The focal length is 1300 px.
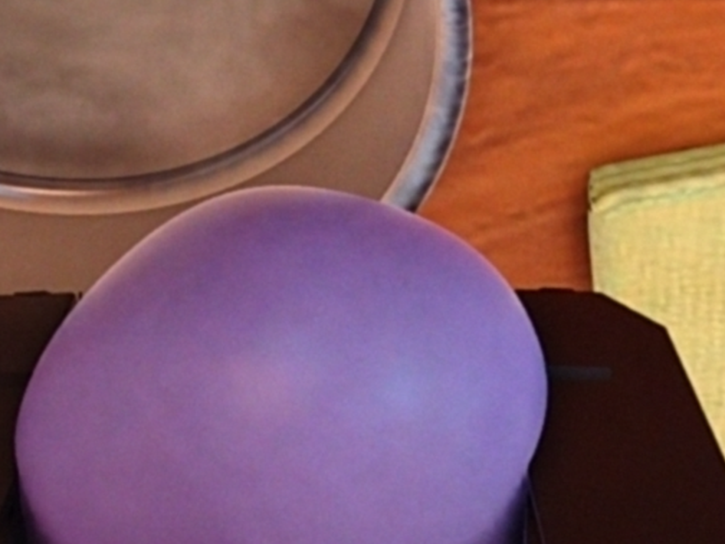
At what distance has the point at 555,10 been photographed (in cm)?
15.7

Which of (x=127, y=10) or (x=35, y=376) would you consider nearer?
(x=35, y=376)

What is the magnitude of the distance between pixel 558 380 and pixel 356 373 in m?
0.02

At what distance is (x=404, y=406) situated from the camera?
7.8cm

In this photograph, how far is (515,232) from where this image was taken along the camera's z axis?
0.18 metres

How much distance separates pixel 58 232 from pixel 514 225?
6.3 centimetres

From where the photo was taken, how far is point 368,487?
0.253 ft

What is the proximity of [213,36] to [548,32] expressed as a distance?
0.04m

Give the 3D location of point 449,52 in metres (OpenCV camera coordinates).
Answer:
(0.008, -0.021, 0.125)

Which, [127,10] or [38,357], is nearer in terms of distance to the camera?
[38,357]

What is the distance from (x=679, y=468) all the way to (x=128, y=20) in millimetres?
96

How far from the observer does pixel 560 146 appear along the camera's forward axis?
173 mm

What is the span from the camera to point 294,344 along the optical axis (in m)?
0.08

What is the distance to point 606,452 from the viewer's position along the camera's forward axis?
86 mm

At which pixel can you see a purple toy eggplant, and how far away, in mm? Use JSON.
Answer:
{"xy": [350, 436], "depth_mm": 77}

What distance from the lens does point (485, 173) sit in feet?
0.58

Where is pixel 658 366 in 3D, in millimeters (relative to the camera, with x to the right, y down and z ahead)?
(21, 7, 92)

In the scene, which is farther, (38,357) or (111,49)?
(111,49)
